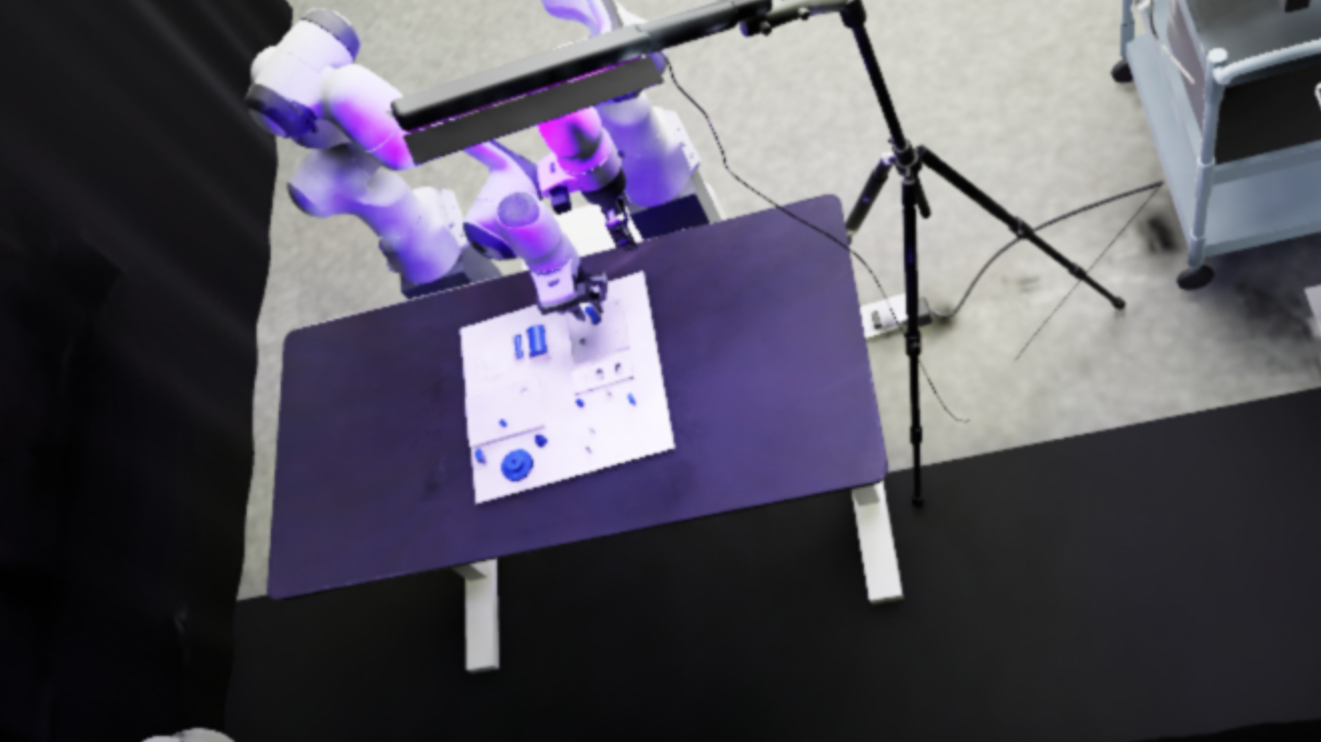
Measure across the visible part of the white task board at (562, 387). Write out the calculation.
Actual size ≈ 38.1 cm
Opposite edges: (467, 414), (659, 360)
Size in pixels = √((659 − 467)² + (414 − 360)²) = 199 px
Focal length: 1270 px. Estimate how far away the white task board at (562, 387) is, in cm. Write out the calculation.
Distance from the camera = focal length × actual size / size in pixels = 1270 × 38.1 / 199 = 243.2 cm
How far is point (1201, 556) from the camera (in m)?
2.620
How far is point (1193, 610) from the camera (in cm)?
258.1
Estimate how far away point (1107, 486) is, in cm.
274.2
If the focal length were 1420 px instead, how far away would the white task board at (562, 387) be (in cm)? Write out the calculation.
Distance from the camera = focal length × actual size / size in pixels = 1420 × 38.1 / 199 = 271.9 cm
